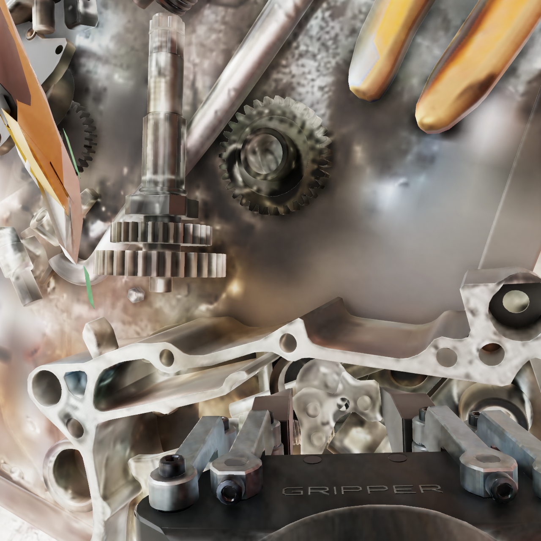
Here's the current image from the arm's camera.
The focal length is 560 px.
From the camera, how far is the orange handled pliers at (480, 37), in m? Approx. 0.219 metres
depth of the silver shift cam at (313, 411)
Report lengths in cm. Approx. 21.5 centimetres
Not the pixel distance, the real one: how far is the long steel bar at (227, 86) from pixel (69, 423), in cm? Approx. 17.3 centimetres
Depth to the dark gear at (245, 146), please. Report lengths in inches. Approx. 10.2 inches
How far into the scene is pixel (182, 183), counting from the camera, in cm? Approx. 26.5 centimetres
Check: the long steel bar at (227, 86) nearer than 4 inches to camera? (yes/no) No
